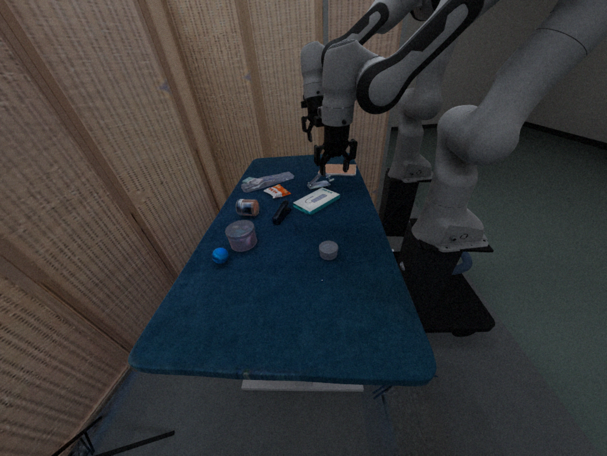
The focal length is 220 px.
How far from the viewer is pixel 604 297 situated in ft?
4.277

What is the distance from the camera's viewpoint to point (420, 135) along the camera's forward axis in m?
0.986

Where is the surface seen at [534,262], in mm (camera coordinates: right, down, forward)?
(1663, 245, 1552)

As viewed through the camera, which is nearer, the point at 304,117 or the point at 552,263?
the point at 304,117

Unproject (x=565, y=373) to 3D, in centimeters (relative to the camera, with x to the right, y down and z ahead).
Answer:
(123.7, 68.5, 102.1)

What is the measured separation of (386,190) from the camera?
1.186 meters

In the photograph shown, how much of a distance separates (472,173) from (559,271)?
161.9cm

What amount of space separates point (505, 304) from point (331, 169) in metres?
1.336

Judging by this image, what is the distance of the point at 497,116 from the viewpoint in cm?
45.6

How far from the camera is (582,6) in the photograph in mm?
385

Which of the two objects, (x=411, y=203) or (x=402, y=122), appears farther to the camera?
(x=411, y=203)

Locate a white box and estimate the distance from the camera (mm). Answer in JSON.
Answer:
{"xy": [302, 204], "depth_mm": 947}

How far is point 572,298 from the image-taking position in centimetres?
131.3

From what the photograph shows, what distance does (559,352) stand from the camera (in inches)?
42.94

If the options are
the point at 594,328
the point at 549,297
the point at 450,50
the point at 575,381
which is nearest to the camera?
the point at 450,50

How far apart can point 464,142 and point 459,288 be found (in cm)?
108.1

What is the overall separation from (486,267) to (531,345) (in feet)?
1.808

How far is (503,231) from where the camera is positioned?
1.836m

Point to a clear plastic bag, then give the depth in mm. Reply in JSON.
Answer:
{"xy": [281, 177], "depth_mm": 1206}
